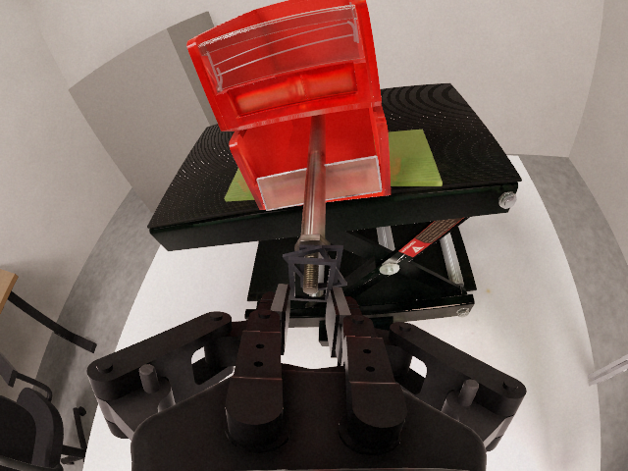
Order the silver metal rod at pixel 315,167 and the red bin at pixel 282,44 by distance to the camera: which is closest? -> the red bin
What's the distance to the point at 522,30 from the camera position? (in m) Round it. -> 1.01 meters
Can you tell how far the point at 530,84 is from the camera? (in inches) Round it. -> 49 inches
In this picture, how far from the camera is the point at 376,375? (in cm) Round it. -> 7 centimeters
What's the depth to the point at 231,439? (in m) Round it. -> 0.05 meters
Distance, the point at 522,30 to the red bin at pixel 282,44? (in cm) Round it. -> 179 centimeters
